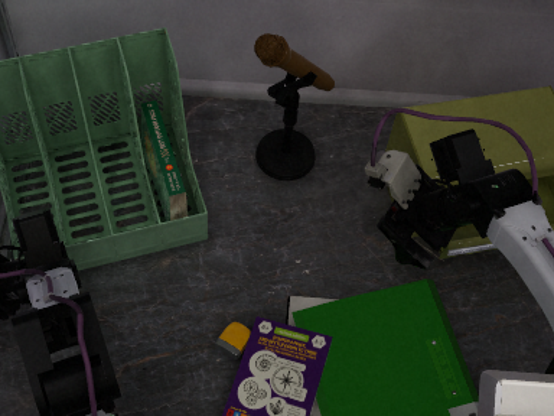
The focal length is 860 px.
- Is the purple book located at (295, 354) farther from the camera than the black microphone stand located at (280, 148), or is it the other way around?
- the black microphone stand
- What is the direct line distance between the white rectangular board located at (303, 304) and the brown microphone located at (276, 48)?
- 1.4ft
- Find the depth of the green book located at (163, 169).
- 4.7ft
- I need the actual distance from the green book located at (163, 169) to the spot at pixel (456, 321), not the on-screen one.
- 1.8ft
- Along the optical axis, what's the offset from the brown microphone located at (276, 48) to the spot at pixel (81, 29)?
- 1.0ft
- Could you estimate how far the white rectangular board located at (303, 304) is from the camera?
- 4.8ft
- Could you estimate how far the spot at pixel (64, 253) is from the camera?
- 4.1ft
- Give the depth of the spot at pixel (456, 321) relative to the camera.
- 4.8ft
